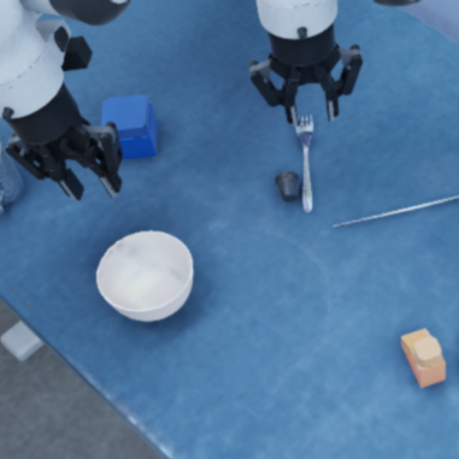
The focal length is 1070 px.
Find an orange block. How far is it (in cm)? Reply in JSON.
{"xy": [422, 346], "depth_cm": 119.2}
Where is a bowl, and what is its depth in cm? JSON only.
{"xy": [164, 282], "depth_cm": 133.3}
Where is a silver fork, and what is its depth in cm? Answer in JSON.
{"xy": [302, 136], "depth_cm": 143.8}
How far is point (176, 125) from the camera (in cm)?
148.6
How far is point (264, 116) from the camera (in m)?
1.482
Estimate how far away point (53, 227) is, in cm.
140.3
